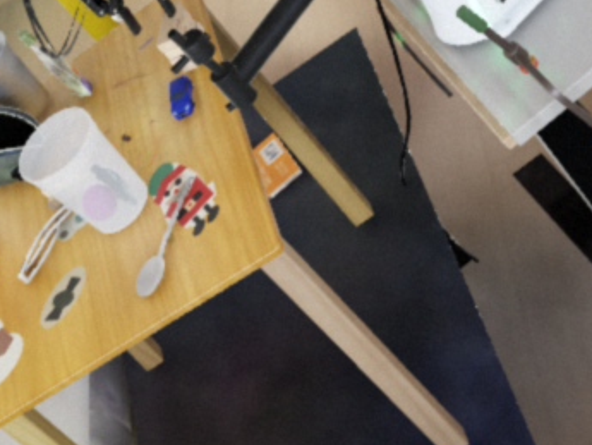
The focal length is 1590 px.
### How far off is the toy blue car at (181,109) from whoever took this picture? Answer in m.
2.10

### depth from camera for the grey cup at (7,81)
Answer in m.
2.26

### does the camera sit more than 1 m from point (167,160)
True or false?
true

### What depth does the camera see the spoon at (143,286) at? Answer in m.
1.94

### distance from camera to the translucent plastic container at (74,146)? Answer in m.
2.05

